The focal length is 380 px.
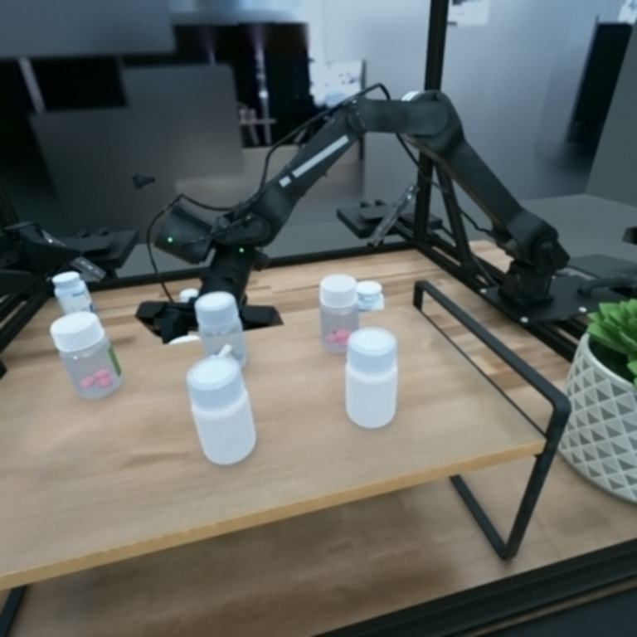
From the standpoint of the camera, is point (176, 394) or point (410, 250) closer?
point (176, 394)

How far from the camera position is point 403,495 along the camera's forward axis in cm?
37.3

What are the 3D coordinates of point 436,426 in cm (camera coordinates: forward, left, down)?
(25.4, -8.0, 7.3)

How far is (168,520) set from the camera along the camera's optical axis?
0.677 feet

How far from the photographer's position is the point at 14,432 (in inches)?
10.63

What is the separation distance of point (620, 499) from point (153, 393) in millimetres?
435

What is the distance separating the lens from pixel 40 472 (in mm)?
239

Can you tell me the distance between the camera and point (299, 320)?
2.231 ft

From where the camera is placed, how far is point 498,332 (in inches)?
24.19

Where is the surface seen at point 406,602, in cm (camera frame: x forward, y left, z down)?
(29.4, -6.9, 22.1)

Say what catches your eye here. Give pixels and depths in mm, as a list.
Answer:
- small white medicine bottle [362, 390]: 239 mm

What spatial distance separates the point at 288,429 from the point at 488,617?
0.20m

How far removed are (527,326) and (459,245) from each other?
22.4 centimetres

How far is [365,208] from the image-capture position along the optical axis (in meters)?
1.25

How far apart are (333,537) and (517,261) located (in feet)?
1.69

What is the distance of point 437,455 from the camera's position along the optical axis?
9.21 inches

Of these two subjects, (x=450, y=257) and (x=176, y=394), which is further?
(x=450, y=257)

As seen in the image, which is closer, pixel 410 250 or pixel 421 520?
pixel 421 520
